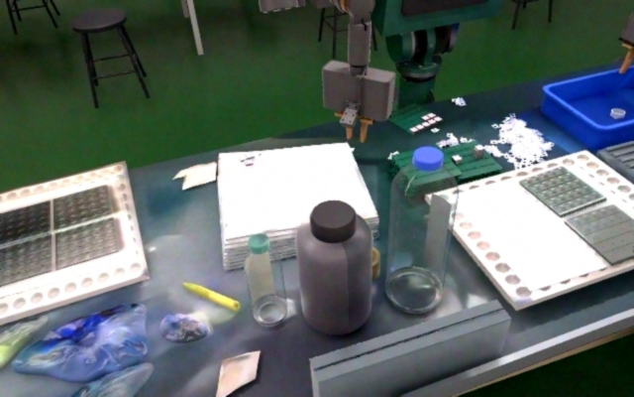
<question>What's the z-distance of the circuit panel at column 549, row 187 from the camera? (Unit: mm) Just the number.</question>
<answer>1049</answer>
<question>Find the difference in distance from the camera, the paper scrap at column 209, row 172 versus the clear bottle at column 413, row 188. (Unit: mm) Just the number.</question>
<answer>482</answer>
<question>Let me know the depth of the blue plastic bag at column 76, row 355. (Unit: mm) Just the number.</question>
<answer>822</answer>
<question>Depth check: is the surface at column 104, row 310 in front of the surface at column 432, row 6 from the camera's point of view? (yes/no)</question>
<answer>Yes</answer>
